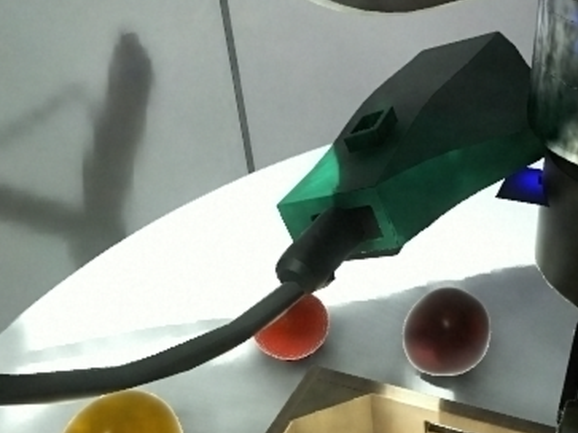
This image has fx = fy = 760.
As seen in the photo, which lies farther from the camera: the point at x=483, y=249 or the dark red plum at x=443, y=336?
The point at x=483, y=249 is the more distant one.
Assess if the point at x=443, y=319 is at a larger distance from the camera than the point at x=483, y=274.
no
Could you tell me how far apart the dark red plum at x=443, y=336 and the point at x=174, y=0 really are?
Estimated: 771 mm.
